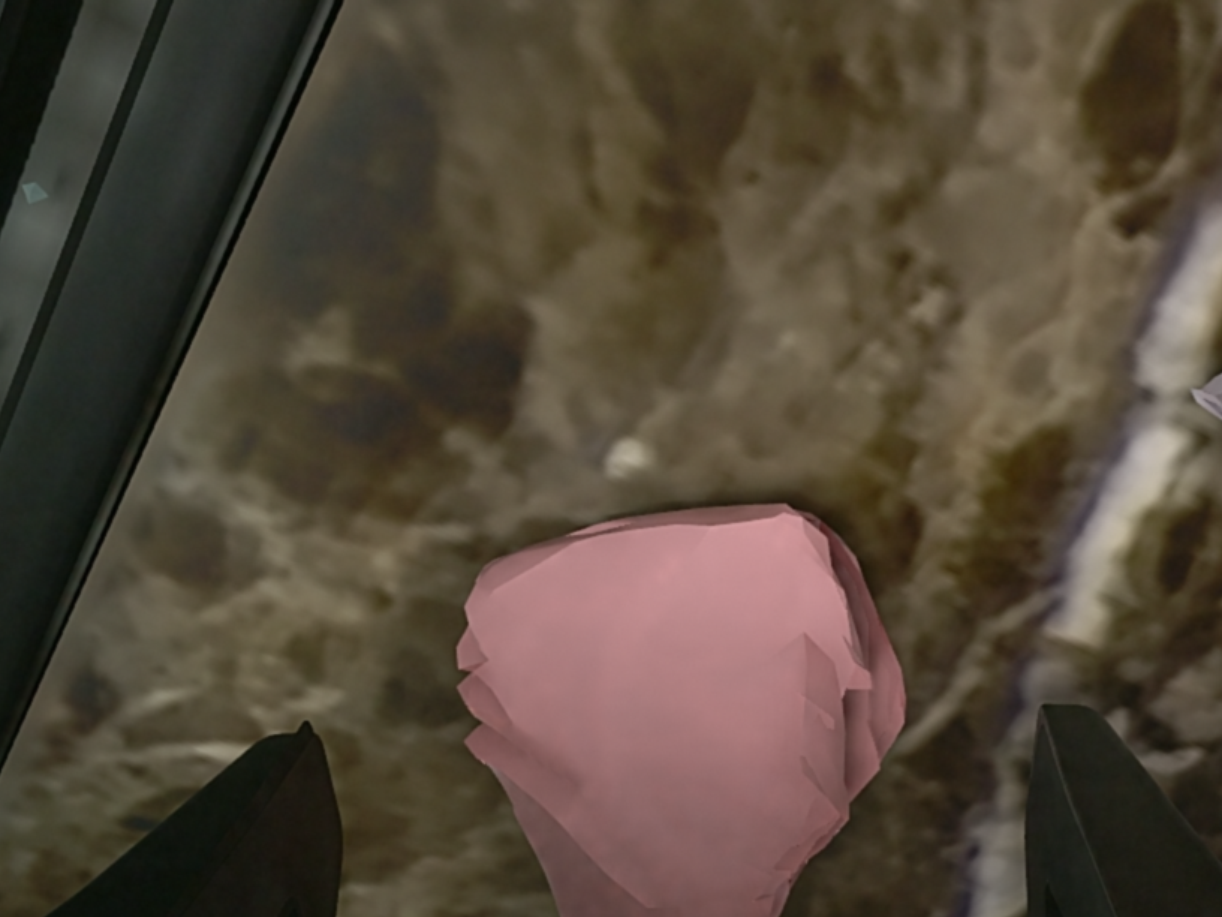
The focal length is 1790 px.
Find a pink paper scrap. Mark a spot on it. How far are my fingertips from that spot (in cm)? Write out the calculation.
Where the fingertips would meet: pixel (659, 792), depth: about 15.2 cm
Pink paper scrap: pixel (665, 634), depth: about 15.2 cm
Forward = object depth - fingertip depth = 15.2 - 15.2 = 0.0 cm
Right of the fingertips: about 0.1 cm
Down from the fingertips: about -1.3 cm
Total distance = sqrt(forward^2 + right^2 + down^2) = sqrt(0.0^2 + 0.1^2 + (-1.3)^2) = 1.3 cm
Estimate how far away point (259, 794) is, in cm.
13.3
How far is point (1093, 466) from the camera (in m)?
0.155
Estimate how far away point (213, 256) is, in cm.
14.3
